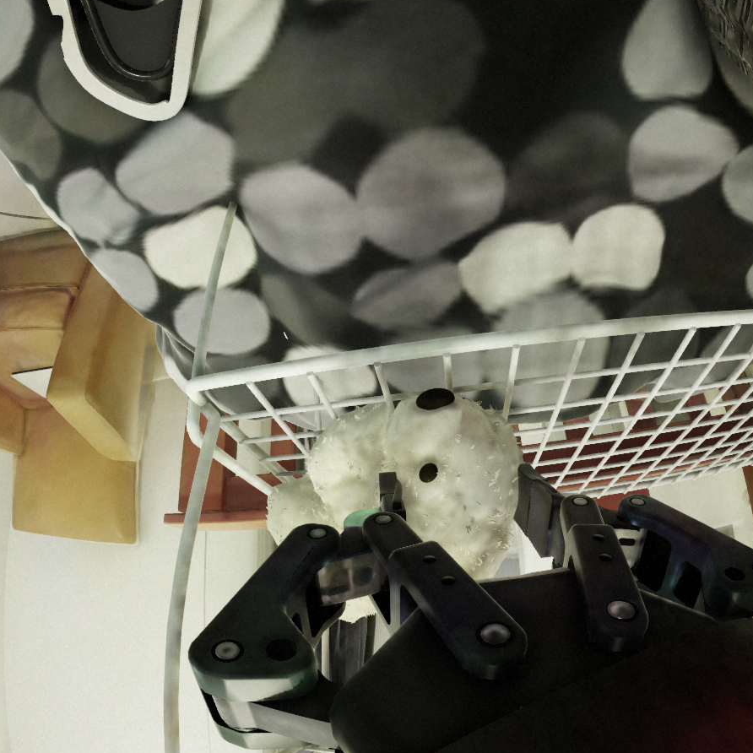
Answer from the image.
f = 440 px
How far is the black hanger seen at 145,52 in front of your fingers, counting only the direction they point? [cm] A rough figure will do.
About 3 centimetres.
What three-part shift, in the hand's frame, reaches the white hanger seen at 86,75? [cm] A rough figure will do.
Left by 18 centimetres, then up by 20 centimetres, then forward by 3 centimetres.
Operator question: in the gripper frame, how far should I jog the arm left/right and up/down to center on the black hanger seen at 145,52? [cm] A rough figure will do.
Left by 14 centimetres, then up by 21 centimetres.
